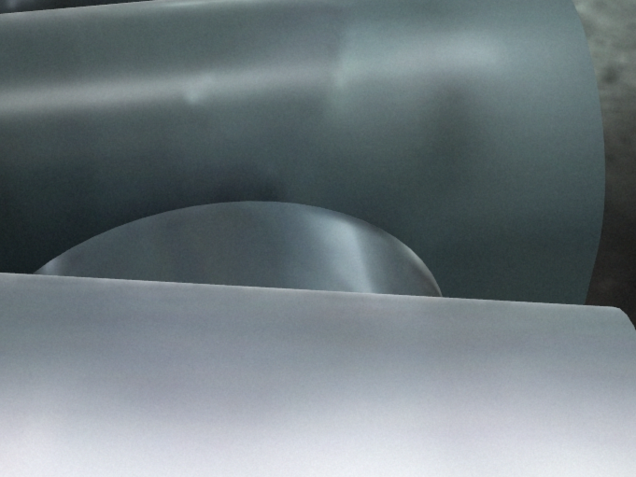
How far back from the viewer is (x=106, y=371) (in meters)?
0.23

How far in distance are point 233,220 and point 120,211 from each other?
15.1 cm

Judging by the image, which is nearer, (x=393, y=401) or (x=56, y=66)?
(x=393, y=401)

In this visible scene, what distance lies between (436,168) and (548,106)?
45 millimetres

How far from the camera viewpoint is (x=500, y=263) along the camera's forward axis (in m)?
0.64

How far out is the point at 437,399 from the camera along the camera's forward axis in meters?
0.23

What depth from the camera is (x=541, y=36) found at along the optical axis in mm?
627

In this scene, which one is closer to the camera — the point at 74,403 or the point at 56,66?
the point at 74,403

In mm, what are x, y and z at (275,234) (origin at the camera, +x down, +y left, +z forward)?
(-1, 11, 450)

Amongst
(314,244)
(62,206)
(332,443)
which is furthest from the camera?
(62,206)

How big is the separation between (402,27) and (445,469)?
422 mm

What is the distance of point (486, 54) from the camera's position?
621 mm

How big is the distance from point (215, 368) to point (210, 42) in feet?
1.30

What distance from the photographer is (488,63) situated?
24.41 inches

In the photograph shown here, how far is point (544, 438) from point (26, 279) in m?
0.08

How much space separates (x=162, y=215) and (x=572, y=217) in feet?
0.72

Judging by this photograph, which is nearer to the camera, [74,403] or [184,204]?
[74,403]

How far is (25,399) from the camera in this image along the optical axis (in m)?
0.22

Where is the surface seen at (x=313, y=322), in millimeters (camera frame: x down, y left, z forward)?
(11, 1, 242)

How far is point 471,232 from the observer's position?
2.048 ft

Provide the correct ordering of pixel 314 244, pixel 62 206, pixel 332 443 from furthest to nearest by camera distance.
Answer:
pixel 62 206 > pixel 314 244 > pixel 332 443

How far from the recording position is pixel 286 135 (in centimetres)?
60.3

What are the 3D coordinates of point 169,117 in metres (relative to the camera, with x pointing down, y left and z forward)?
(-0.041, 0.050, 0.599)
